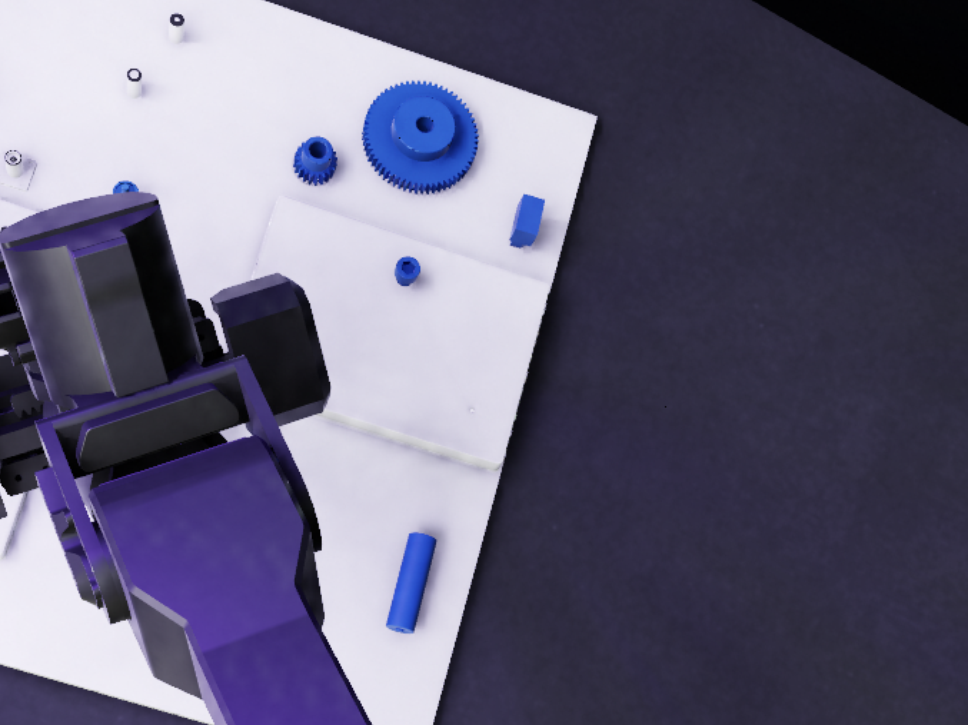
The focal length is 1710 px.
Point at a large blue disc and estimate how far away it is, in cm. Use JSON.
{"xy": [429, 133], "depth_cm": 90.5}
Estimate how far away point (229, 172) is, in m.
0.899
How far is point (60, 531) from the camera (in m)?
0.568
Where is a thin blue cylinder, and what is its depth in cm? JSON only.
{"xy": [421, 565], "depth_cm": 85.7}
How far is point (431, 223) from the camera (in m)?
0.916
